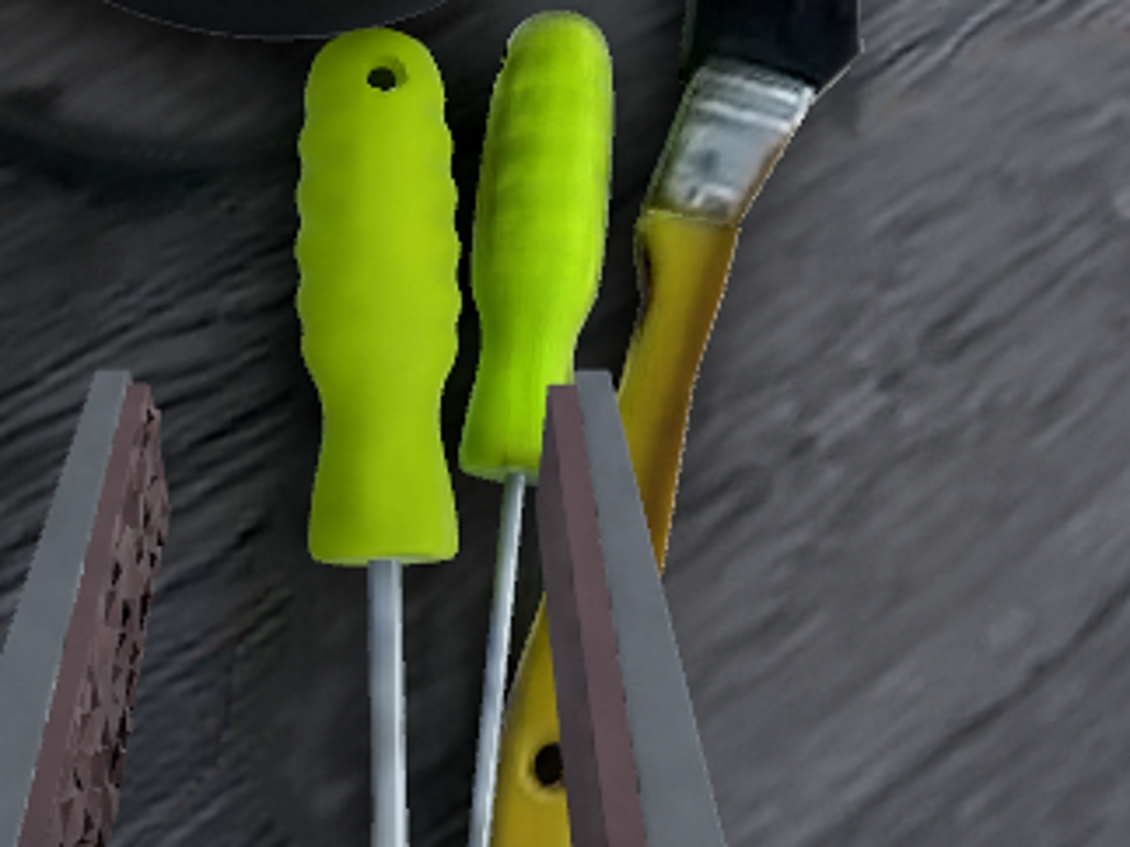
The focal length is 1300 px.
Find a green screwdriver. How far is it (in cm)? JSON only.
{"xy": [379, 145], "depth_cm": 19.3}
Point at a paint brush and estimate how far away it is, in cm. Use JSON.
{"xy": [802, 1], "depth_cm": 22.9}
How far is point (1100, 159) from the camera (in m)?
0.243
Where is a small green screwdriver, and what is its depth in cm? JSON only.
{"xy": [565, 222], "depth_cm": 20.0}
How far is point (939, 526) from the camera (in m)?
0.218
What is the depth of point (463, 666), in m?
0.199
